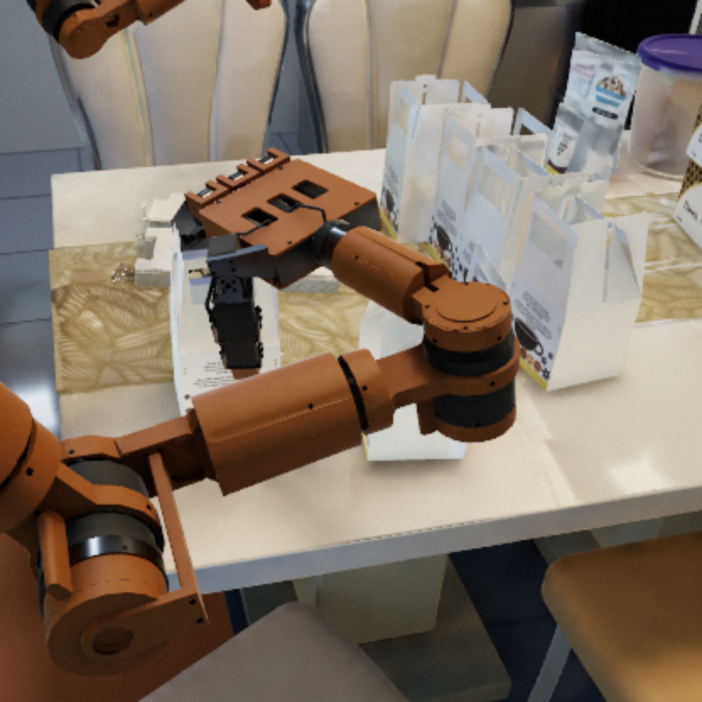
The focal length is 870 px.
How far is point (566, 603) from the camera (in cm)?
107.7
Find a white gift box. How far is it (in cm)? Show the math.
Location: (581, 299)
Endpoints: (561, 387), (591, 182)
Apparent size = sqrt((591 - 561)**2 + (387 - 182)**2) = 207 px
Physical size ~ 23.1 cm
Depth = focal length * physical size / apparent size = 870 * 23.1 / 207 = 97.1 cm
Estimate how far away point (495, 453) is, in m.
0.900
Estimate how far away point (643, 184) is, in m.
1.447
